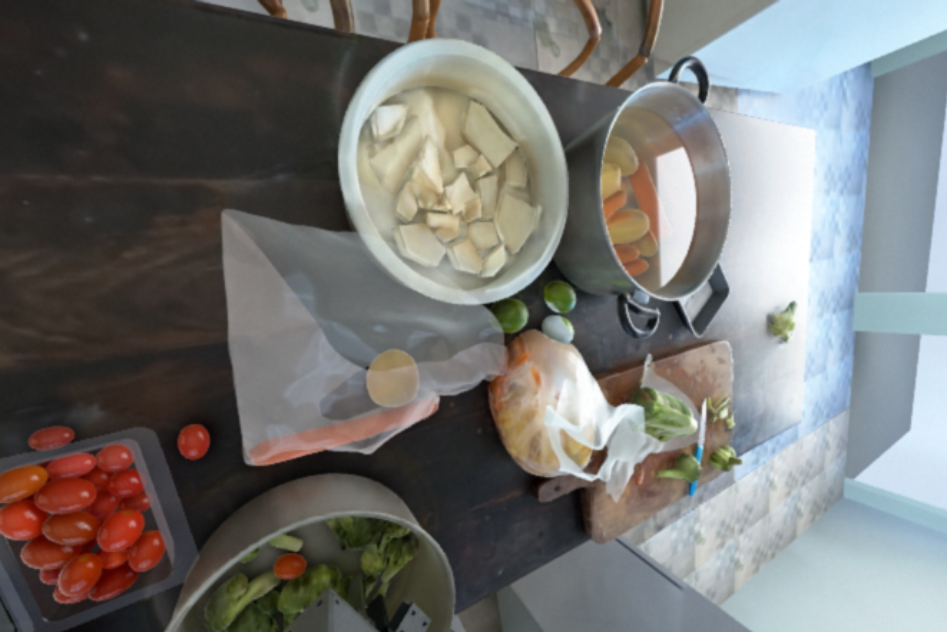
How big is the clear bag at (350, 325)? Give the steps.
Physical size ≈ 22.2 cm
Edge pixels: (227, 338), (490, 312)
Size in the image = sqrt((490 - 227)^2 + (338 - 312)^2) = 264 px
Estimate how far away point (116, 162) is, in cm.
28.7
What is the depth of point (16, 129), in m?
0.26
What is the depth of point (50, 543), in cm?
26.7
